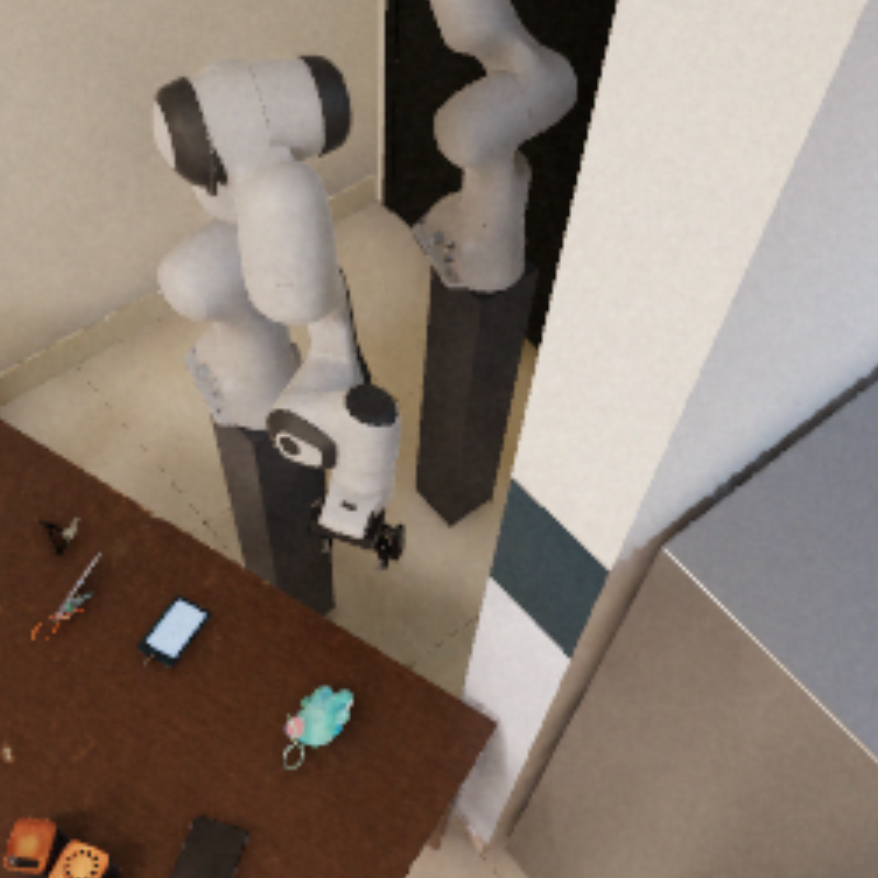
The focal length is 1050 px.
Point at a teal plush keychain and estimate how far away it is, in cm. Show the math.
Pixel: (327, 718)
Endpoints: (290, 736), (352, 697)
Apparent size = sqrt((352 - 290)^2 + (736 - 697)^2) = 73 px
Physical size: about 11.1 cm
Depth = focal length * physical size / apparent size = 1050 * 11.1 / 73 = 159.7 cm
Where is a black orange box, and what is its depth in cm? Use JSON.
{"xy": [89, 876], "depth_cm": 138.1}
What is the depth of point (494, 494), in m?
2.672
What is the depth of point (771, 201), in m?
0.634
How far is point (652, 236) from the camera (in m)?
0.731
